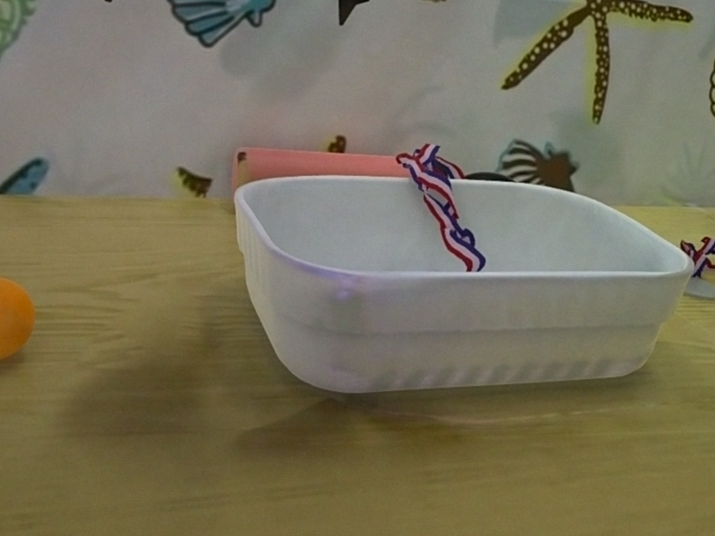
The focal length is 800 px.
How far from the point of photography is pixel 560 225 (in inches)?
21.91

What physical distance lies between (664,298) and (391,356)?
153mm

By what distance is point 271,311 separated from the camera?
40.6 cm

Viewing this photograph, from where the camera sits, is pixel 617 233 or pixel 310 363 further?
pixel 617 233

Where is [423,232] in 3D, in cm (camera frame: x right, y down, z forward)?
(4.4, -2.4, 53.8)

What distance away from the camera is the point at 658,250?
48.0 cm

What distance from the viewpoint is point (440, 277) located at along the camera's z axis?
0.38 m

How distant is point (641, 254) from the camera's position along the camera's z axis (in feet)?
1.62

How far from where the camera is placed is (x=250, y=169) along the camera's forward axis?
616mm

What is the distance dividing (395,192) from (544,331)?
15.2 cm

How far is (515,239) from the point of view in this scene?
1.849ft

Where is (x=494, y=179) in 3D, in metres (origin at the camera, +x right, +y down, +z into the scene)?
(0.117, -0.076, 0.682)

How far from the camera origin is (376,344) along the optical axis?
1.269ft

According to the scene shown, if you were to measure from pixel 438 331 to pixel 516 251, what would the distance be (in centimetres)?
19.1

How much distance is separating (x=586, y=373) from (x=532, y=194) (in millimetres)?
159

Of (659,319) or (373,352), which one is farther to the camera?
(659,319)

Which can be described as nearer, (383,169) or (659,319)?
(659,319)
